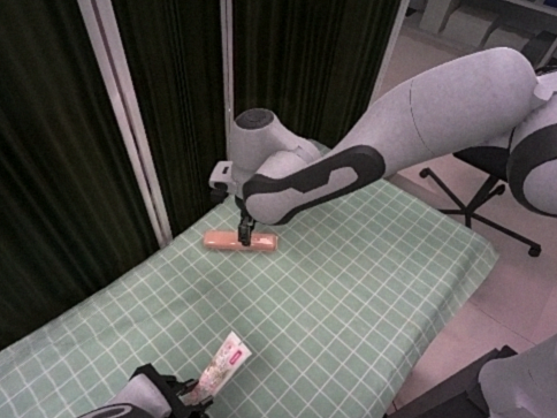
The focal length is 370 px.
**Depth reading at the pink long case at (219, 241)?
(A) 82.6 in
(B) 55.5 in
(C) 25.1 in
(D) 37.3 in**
D

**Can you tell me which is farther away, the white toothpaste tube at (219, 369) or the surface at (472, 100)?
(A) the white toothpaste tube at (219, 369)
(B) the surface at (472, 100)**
A

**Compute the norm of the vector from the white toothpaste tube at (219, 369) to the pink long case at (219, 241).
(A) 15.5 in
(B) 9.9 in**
A

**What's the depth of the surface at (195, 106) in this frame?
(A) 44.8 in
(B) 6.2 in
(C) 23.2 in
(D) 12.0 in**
A

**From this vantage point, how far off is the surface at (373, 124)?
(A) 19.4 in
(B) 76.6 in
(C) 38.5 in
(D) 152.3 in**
A

